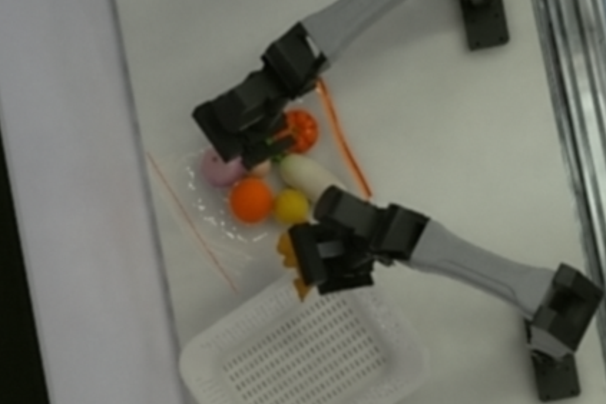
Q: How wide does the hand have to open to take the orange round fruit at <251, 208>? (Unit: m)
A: Approximately 0.07 m.
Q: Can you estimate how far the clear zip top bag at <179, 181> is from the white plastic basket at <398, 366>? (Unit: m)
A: Approximately 0.49 m.
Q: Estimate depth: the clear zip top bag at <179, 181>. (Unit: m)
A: Approximately 1.84 m.
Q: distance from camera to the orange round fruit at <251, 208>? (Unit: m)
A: Approximately 1.80 m.
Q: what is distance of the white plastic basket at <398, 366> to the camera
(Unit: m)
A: Approximately 1.82 m.
